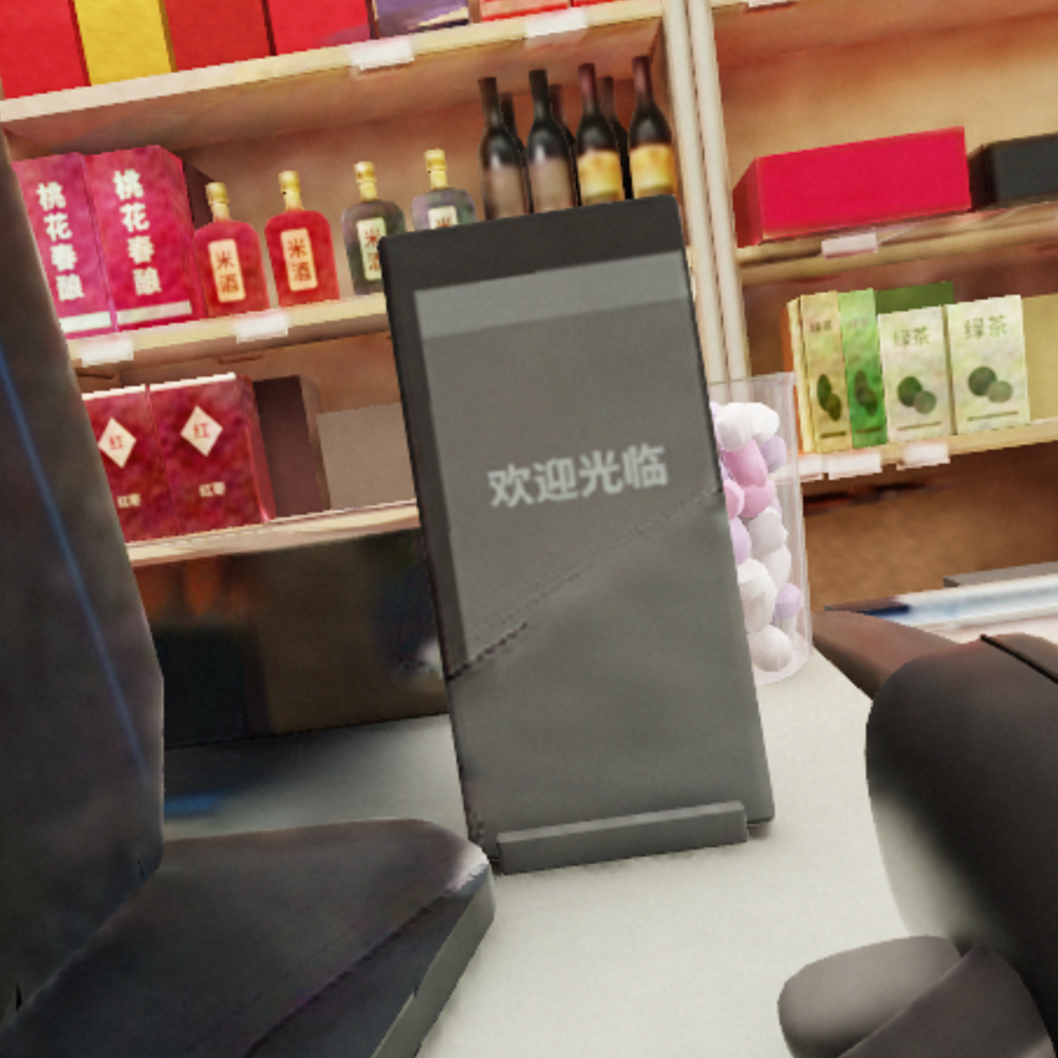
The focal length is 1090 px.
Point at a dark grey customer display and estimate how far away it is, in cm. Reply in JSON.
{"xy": [595, 473], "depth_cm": 29.2}
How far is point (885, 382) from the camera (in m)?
1.776
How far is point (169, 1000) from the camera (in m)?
0.212
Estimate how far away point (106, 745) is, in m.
0.231
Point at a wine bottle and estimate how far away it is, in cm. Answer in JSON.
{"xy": [598, 136], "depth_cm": 172.5}
